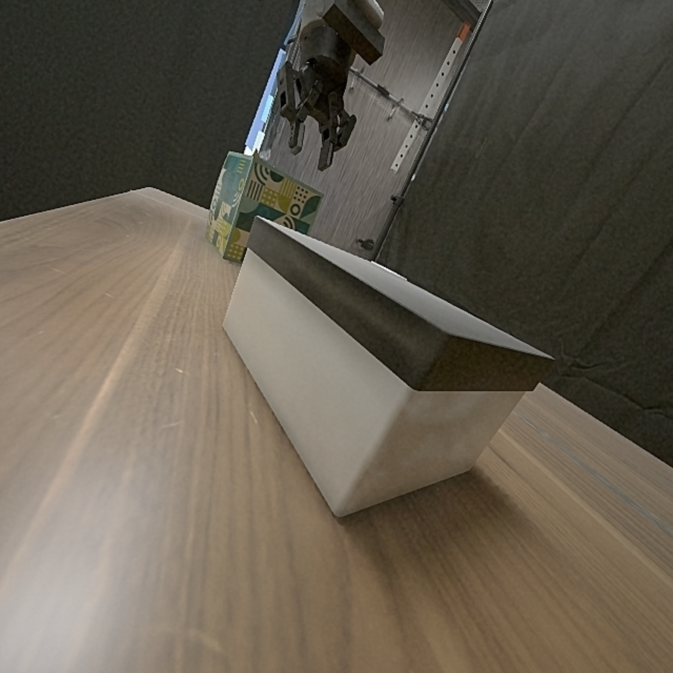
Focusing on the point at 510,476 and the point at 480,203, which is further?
the point at 480,203

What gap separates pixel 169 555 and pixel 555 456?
30.3 centimetres

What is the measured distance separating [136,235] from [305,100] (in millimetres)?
301

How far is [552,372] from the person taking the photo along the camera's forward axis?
0.559 meters

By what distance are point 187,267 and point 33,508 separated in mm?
272

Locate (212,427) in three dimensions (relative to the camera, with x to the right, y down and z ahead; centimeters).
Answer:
(-5.3, 3.9, 13.2)

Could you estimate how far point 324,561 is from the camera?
0.329ft

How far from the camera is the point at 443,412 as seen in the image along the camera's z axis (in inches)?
4.74

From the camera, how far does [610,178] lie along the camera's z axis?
552 mm

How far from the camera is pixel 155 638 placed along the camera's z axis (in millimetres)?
69

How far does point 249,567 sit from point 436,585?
67 mm

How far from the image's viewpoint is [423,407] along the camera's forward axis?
0.108 meters

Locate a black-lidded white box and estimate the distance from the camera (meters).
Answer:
(349,429), 0.116 meters

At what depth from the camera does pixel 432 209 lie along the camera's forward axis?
37.85 inches

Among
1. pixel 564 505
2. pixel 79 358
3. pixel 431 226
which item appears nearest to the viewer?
pixel 79 358

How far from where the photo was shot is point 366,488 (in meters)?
0.116

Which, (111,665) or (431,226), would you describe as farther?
(431,226)

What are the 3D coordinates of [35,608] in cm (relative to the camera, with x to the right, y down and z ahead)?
(-6.4, 5.8, 6.5)
